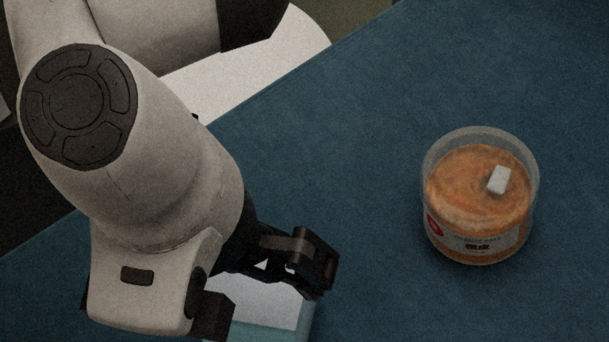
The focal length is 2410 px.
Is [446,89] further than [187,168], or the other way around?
[446,89]

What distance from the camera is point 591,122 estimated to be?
1806mm

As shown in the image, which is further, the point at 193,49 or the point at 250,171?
the point at 250,171

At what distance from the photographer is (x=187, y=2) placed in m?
1.39

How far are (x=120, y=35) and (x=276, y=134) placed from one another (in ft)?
1.42

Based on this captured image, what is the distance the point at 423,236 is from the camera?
5.791ft

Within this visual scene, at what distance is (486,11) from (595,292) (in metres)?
0.25

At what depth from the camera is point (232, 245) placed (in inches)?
58.95

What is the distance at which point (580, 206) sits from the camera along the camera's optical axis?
69.75 inches

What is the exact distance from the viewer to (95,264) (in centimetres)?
145.9

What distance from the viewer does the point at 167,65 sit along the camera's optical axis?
1.42m

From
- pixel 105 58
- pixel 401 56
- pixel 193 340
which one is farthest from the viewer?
pixel 401 56

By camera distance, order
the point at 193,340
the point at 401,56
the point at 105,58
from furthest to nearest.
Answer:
the point at 401,56, the point at 193,340, the point at 105,58

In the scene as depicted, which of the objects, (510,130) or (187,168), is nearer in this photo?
(187,168)

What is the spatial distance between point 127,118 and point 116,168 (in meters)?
0.03

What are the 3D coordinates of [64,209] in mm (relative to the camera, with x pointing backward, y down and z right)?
(-1968, 31, -196)

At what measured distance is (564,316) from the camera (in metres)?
1.73

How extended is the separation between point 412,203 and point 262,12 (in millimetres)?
414

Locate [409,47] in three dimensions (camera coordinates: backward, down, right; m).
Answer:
(-1.846, -0.095, 0.081)

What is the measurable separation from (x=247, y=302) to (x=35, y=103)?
14.55 inches

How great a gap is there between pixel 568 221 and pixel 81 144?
542mm

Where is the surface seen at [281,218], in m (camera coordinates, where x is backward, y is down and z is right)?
(-1.777, 0.035, -0.017)

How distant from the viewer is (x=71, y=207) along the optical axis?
1971 millimetres
